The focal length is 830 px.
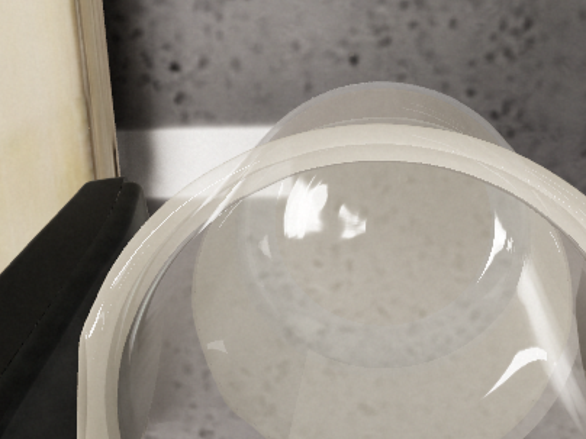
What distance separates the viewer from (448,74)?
0.514ft

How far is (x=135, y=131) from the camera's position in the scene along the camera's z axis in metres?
0.167

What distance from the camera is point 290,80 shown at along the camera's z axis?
0.161 m

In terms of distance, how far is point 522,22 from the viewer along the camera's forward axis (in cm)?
15.2

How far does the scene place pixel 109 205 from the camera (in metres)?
0.077

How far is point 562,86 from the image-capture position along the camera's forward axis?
0.155m

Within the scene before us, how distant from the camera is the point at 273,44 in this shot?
6.26 inches

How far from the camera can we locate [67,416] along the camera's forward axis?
0.066 m

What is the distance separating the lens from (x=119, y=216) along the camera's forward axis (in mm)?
75
